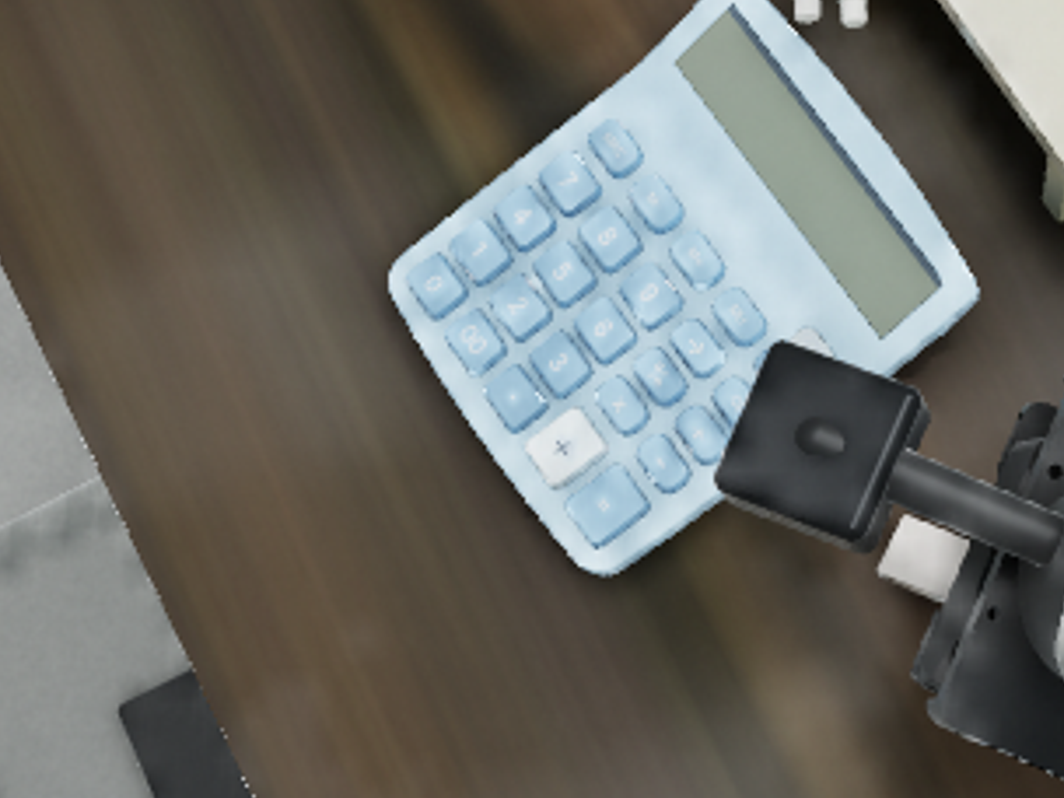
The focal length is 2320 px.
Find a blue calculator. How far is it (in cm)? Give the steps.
Pixel: (551, 306)
Edges: (479, 437), (871, 124)
Span in the image = √((871 − 479)² + (437 − 124)²) = 502 px
True span ≈ 15.3 cm
Distance = focal length × true span / span in the image = 2320 × 15.3 / 502 = 70.7 cm
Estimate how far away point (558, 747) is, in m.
0.710
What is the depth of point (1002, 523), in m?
0.570
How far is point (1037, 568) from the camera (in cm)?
58.0
